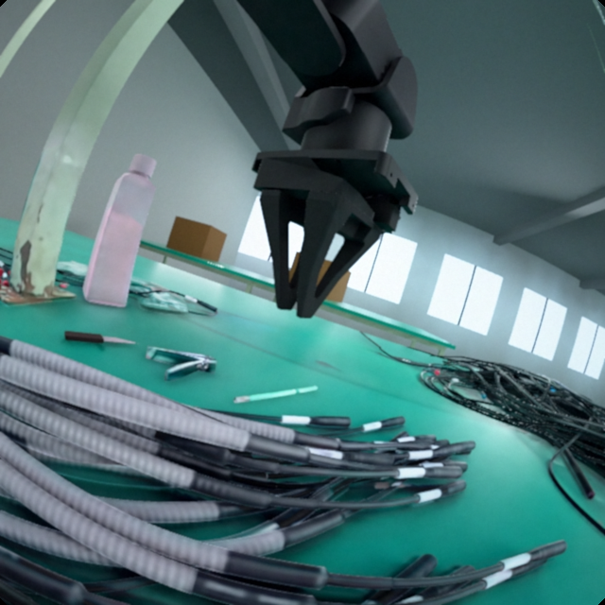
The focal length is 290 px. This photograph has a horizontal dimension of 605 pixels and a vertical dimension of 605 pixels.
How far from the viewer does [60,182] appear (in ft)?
0.63

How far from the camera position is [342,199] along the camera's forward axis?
0.478 ft

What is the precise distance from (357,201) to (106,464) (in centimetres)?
17.6

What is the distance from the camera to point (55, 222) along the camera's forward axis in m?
0.20

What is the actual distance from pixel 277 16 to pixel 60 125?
234 mm

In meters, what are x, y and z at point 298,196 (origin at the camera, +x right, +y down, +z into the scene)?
(-0.003, -0.067, 0.175)

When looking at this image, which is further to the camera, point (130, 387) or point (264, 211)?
point (264, 211)

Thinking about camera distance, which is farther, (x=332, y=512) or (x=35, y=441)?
(x=332, y=512)

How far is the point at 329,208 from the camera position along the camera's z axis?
0.15 meters

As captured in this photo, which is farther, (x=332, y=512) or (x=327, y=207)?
(x=327, y=207)

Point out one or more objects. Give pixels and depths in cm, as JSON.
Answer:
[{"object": "pale rectangular post", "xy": [92, 103], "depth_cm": 18.4}, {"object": "small craft knife", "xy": [86, 337], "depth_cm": 17.6}, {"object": "clear plastic bag", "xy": [166, 297], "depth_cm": 42.6}, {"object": "pink plastic bottle", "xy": [103, 274], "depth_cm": 27.3}, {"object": "pale green stick", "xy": [298, 390], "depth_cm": 24.0}]

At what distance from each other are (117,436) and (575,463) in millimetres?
392

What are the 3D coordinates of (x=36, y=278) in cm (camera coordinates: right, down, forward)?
(-25.4, -2.3, 19.6)

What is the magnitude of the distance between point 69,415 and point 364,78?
0.23 m

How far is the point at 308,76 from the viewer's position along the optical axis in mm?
157

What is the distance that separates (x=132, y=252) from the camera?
29.3 cm

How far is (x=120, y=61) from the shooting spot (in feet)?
0.61

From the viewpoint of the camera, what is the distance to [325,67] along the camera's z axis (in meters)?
0.14
